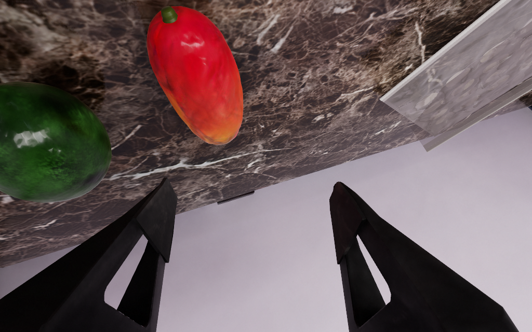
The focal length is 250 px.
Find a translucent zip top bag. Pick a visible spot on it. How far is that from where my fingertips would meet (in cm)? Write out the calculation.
Where the fingertips would meet: pixel (256, 190), depth ≈ 13.0 cm
Translucent zip top bag: pixel (488, 70), depth ≈ 28.0 cm
Forward = object depth - fingertip depth = 28.0 - 13.0 = 15.0 cm
Right of the fingertips ≈ 25.5 cm
Down from the fingertips ≈ -12.0 cm
Total distance = √(forward² + right² + down²) = √(15.0² + 25.5² + (-12.0)²) = 31.9 cm
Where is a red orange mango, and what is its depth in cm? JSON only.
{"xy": [197, 46], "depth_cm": 12.3}
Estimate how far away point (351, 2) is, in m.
0.179
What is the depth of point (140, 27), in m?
0.144
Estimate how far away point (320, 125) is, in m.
0.318
